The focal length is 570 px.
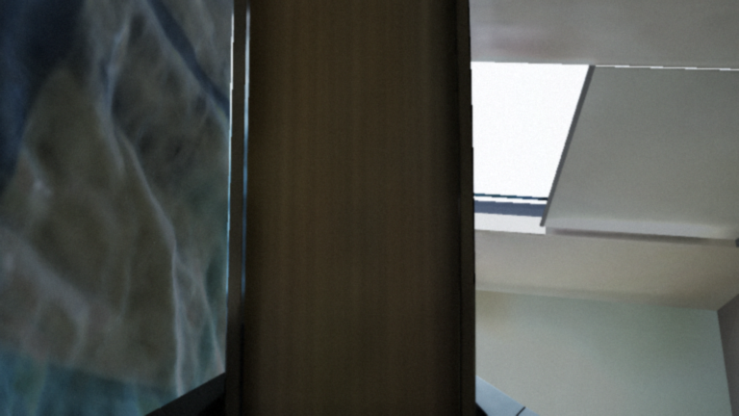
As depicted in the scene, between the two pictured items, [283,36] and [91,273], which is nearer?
[283,36]

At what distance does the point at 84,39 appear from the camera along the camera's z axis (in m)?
0.224

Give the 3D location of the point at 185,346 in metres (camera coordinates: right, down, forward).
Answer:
(-0.103, 0.077, 0.322)

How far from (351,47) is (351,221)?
0.041 metres

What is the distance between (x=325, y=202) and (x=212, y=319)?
0.822 feet

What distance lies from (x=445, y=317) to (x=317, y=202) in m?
0.038

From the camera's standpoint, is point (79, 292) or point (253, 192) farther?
point (79, 292)

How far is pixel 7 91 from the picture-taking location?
18.9cm

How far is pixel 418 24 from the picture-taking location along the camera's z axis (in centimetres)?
13.4

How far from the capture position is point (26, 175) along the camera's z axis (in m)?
0.201

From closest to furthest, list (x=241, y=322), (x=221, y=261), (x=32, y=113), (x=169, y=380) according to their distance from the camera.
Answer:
(x=241, y=322)
(x=32, y=113)
(x=169, y=380)
(x=221, y=261)

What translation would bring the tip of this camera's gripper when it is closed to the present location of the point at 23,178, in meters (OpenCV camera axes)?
(-0.117, -0.057, 0.038)

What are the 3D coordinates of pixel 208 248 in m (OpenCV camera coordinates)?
(-0.100, 0.025, 0.357)

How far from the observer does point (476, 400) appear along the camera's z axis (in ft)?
0.427

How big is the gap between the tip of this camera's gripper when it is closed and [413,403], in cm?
4.1

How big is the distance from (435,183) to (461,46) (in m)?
0.032

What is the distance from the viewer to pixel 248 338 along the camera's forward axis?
125 millimetres

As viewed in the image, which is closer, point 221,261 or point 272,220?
point 272,220

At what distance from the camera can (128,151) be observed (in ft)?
0.867

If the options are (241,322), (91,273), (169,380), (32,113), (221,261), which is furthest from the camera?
(221,261)

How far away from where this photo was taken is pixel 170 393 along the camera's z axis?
29.0 centimetres

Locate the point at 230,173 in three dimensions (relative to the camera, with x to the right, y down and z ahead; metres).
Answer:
(-0.031, -0.008, 0.127)

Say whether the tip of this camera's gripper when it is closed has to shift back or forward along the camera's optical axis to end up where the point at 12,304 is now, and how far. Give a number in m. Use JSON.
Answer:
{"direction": "forward", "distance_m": 0.033}

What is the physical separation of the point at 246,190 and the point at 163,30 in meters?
0.197

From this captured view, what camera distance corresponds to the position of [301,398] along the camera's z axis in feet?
0.406

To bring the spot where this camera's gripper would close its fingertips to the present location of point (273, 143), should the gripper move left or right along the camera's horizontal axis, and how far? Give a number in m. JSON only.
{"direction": "left", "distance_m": 0.019}

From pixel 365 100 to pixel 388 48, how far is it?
0.045ft
